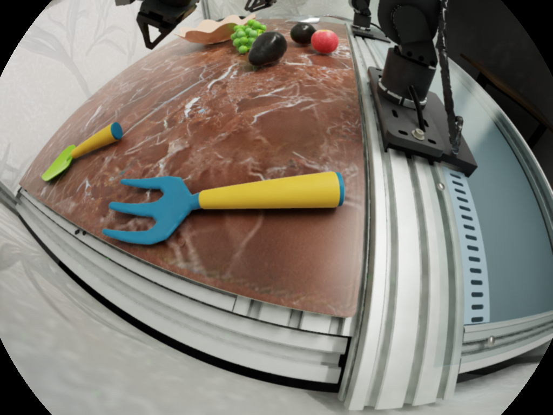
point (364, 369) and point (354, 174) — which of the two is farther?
point (354, 174)

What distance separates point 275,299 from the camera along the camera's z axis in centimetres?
12.9

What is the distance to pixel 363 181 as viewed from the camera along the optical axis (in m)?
0.178

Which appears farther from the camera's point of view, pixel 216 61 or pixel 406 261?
pixel 216 61

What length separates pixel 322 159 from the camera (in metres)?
0.193

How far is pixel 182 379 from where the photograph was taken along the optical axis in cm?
9.5

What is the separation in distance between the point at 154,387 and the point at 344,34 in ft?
2.868

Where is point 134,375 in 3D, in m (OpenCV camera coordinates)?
(-0.077, 0.091, 0.069)

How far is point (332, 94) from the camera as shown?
0.858ft

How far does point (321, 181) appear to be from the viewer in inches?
5.69

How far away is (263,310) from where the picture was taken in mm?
136

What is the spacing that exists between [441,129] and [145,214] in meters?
0.340

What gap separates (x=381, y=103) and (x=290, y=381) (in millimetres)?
895

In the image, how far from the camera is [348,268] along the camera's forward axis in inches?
5.43

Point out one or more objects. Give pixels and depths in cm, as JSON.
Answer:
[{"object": "spatula", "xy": [62, 163], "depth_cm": 22.1}, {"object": "red fruit", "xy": [327, 44], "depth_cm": 33.6}, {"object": "dark avocado", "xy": [298, 34], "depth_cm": 36.7}, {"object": "toy fork", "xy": [269, 192], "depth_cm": 14.7}, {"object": "beige bowl", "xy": [213, 35], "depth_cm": 39.6}]

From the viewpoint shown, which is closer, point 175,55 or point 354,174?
point 354,174

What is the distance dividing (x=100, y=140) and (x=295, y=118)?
0.889 ft

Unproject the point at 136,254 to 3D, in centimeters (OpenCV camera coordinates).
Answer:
(-11.6, 3.9, 14.6)
